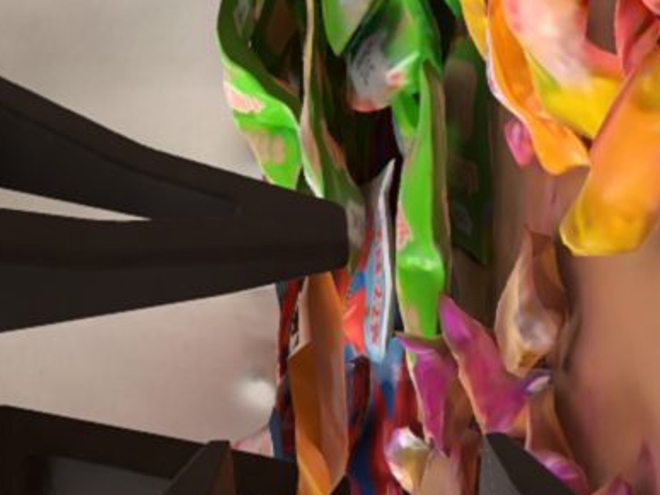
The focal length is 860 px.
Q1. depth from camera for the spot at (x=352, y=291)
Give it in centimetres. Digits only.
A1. 51.2

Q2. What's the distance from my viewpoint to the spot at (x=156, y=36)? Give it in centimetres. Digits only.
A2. 70.5

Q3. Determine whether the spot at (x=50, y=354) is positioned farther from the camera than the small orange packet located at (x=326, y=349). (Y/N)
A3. Y.

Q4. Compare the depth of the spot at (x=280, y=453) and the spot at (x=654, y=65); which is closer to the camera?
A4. spot at (x=654, y=65)

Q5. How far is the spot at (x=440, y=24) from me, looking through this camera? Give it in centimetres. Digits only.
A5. 48.9

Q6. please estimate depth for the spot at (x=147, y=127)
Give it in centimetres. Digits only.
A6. 71.5

